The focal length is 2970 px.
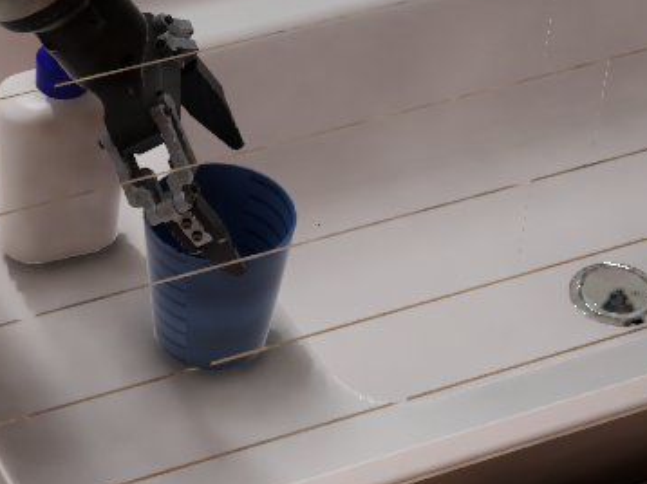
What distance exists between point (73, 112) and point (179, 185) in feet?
0.482

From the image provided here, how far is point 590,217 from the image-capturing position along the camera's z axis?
6.484ft

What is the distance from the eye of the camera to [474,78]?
6.454ft

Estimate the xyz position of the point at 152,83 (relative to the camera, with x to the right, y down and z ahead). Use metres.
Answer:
(-0.087, -0.081, 1.516)

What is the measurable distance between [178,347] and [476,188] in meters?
0.410

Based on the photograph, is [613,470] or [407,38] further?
[407,38]

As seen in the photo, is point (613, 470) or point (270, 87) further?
point (270, 87)

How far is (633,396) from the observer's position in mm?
1566

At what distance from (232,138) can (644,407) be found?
0.894 ft

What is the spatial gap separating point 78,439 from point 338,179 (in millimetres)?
415

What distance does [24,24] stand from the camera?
1.464 metres

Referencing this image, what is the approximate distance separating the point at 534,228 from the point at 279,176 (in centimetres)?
17.5

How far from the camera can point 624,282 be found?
192.5cm

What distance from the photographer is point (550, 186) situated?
199.3cm

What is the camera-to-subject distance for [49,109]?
1611mm

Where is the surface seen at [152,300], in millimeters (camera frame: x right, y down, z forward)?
(-93, 32, 1619)

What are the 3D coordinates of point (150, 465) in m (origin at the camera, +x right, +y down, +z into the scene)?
(-0.092, 0.118, 1.574)

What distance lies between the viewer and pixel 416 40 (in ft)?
6.329

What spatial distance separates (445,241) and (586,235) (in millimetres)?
96

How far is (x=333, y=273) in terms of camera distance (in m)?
1.911
